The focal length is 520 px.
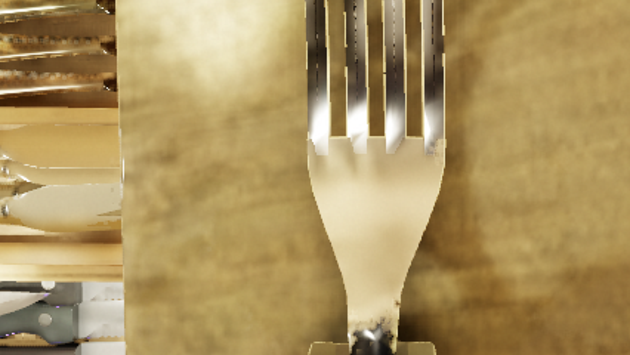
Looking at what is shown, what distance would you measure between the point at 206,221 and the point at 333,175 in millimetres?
25

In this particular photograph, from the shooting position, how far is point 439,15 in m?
0.078

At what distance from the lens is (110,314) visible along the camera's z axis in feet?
0.854

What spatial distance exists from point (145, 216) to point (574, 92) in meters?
0.080

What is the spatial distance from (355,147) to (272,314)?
1.36 inches

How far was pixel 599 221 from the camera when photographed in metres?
0.087

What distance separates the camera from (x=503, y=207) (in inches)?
3.54

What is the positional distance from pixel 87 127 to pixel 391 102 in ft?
0.617

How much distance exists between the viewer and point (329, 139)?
91mm

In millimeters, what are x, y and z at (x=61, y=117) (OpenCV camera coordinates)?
(-93, -24, 211)

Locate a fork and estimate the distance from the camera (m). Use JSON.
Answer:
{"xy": [385, 184], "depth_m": 0.089}

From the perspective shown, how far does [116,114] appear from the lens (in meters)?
0.208

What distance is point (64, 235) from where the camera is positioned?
0.252 metres

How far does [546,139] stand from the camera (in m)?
0.087

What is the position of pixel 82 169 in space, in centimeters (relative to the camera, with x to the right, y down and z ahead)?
(-9.8, -0.5, 24.3)
